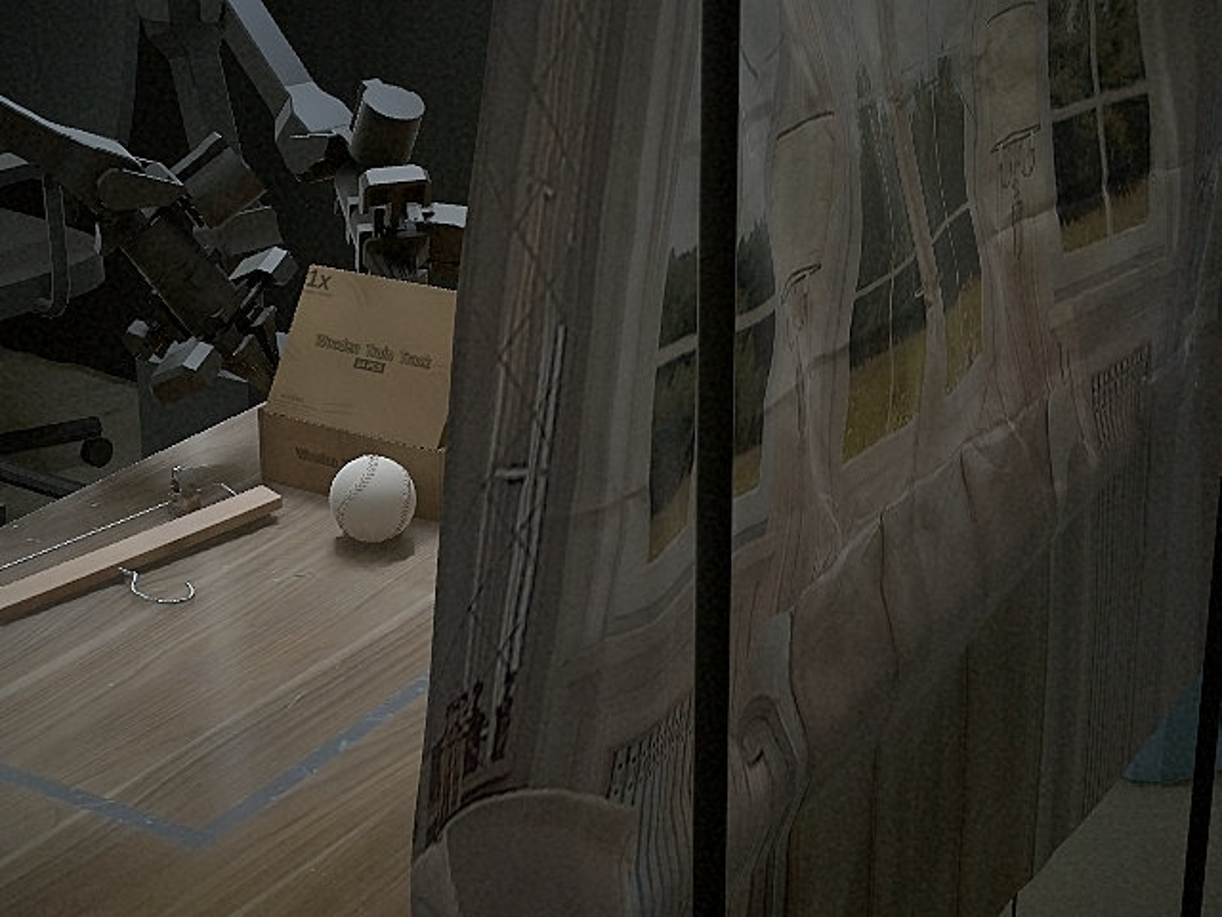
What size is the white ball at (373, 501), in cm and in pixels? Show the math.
Actual size ≈ 7.4 cm
Opposite edges: (373, 454), (373, 542)
Size in the image = 542 - 454 = 88 px
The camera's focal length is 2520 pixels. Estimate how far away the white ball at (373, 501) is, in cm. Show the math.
Depth = focal length · actual size / size in the image = 2520 · 7.4 / 88 = 211.9 cm
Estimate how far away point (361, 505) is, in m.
2.10
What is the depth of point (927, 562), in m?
2.00
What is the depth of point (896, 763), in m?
2.04
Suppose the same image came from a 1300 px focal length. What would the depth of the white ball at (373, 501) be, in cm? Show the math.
Depth = focal length · actual size / size in the image = 1300 · 7.4 / 88 = 109.3 cm
